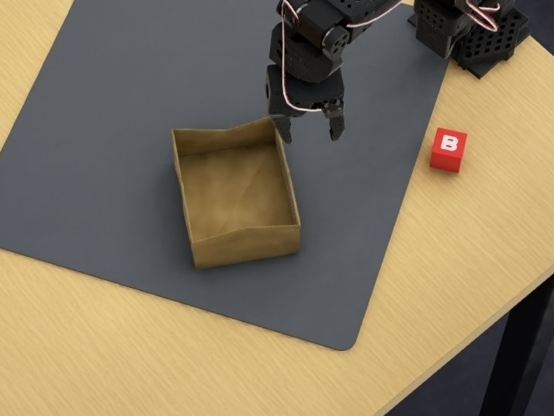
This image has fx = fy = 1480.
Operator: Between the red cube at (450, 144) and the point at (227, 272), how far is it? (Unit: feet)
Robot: About 0.8 ft.
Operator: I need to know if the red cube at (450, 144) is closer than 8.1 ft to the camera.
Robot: yes
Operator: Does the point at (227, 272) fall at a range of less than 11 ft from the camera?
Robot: yes
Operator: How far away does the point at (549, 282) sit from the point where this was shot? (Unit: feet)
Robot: About 5.4 ft from the camera.
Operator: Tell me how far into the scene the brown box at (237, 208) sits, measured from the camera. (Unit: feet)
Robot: Its depth is about 4.7 ft.
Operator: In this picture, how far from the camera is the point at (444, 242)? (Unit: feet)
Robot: Depth: 4.7 ft.
